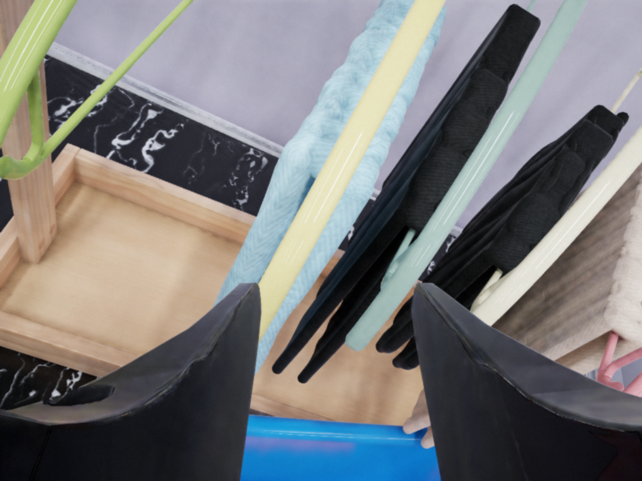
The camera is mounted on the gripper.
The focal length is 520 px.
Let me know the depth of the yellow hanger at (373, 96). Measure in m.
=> Estimated at 0.194m.
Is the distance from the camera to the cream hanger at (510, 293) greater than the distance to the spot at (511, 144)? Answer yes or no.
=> No
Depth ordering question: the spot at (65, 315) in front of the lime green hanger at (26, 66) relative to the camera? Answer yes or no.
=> No
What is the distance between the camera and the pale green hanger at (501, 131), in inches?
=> About 9.6in from the camera.
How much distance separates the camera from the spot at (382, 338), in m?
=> The depth is 0.451m.
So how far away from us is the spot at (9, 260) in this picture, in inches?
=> The spot at (9, 260) sits about 21.5in away.
